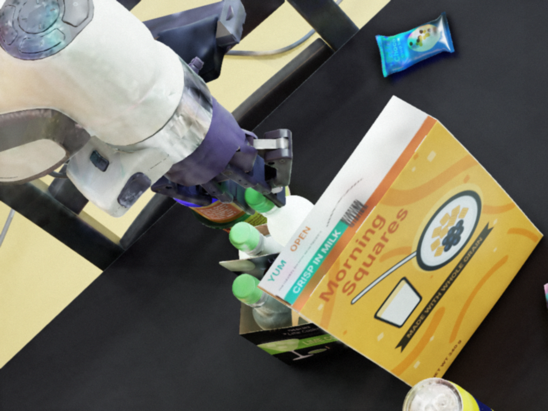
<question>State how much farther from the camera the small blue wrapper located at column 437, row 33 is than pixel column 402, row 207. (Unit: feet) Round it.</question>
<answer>1</answer>
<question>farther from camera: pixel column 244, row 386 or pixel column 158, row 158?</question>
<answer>pixel column 244, row 386</answer>
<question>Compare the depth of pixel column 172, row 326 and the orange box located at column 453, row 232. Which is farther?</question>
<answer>pixel column 172, row 326</answer>
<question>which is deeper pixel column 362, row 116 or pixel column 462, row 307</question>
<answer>pixel column 362, row 116</answer>
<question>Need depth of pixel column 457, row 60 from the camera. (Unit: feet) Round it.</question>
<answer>5</answer>
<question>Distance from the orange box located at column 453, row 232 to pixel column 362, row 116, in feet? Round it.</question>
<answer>1</answer>
